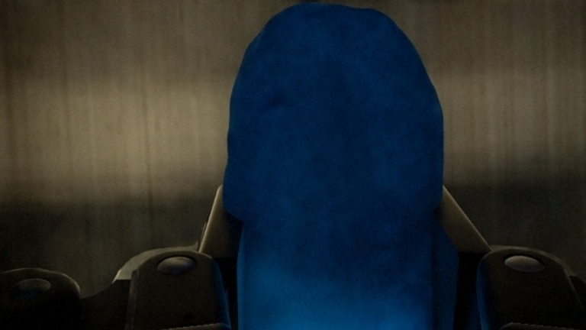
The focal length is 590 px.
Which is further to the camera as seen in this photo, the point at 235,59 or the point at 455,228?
the point at 235,59

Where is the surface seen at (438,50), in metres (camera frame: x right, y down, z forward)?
(0.041, -0.032, 0.169)

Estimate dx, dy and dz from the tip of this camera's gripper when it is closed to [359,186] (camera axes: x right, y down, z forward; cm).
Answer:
(0.3, -0.9, -3.4)

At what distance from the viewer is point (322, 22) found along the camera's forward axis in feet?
0.32

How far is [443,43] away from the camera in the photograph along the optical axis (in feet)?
0.55

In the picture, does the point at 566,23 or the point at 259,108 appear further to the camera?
the point at 566,23

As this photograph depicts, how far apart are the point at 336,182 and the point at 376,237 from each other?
0.038 feet

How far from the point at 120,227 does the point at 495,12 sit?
0.12 metres

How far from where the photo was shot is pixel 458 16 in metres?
0.17

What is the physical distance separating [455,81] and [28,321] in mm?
133

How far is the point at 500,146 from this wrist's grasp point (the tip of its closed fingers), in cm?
6.9

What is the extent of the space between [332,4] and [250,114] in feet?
0.08

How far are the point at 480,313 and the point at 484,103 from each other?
0.10 metres

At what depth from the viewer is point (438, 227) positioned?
4.00 inches

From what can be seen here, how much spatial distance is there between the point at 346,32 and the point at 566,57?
0.10 m

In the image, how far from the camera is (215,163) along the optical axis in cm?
16.8

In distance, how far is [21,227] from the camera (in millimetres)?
166

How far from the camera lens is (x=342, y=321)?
0.10 m

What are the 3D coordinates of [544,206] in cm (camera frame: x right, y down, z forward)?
(7.3, 1.2, 17.2)

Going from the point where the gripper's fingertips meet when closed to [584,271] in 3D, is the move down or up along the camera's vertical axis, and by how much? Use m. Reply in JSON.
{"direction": "down", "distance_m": 0.019}

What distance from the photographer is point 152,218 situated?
16.8 centimetres

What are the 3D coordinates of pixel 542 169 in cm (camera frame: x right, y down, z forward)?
(7.2, 0.1, 17.2)

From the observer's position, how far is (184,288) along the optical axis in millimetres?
75

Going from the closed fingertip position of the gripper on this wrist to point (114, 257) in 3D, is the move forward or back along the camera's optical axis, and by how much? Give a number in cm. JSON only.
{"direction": "forward", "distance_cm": 3.9}

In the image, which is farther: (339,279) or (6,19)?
(6,19)
